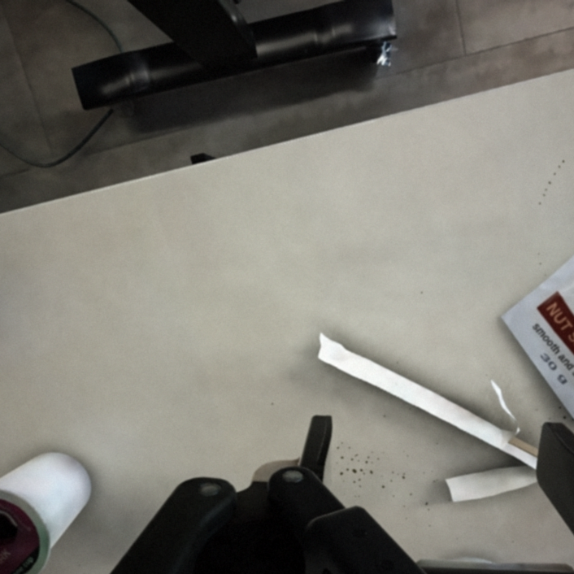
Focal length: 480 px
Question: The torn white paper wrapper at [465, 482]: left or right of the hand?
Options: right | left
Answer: right

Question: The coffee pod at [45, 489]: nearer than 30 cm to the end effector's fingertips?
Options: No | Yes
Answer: Yes

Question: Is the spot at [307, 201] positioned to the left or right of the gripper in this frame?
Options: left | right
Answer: left

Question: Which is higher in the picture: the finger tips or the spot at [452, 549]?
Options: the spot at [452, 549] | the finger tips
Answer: the finger tips

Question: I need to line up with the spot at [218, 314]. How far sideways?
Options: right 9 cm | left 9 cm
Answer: left 9 cm

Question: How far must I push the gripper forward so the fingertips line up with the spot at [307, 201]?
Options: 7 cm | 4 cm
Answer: 7 cm

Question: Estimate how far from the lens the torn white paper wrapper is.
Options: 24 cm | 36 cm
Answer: 24 cm

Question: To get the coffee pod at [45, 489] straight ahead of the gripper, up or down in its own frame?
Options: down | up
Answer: down

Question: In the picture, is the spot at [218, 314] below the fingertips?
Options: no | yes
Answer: no

